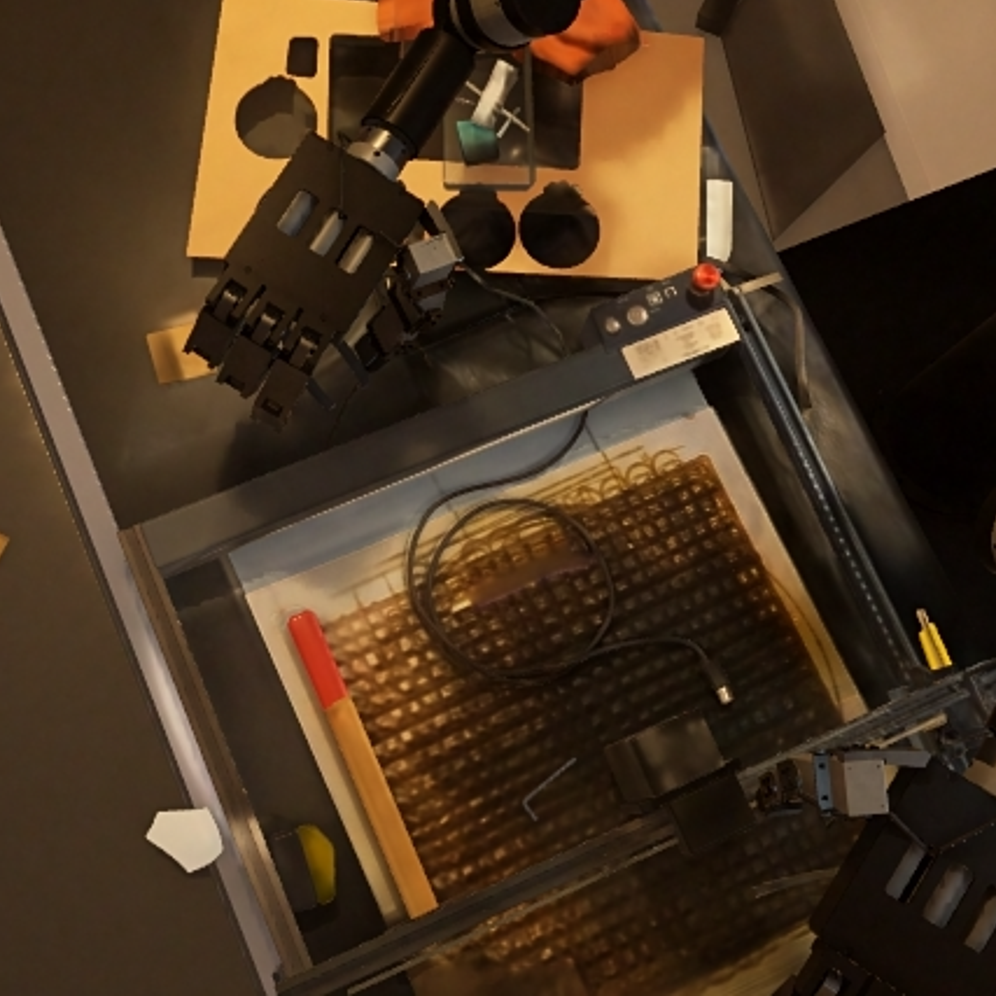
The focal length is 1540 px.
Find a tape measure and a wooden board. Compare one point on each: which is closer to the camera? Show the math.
Tape measure: pixel (313, 852), depth ≈ 121.2 cm
Wooden board: pixel (651, 204), depth ≈ 136.6 cm
Depths: 121.2 < 136.6
Closer: tape measure
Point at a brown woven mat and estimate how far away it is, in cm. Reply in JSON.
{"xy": [684, 546], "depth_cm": 132.7}
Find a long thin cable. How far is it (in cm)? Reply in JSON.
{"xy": [714, 675], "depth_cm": 128.9}
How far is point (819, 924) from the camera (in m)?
0.874
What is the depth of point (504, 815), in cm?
125.4
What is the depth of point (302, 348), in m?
1.083
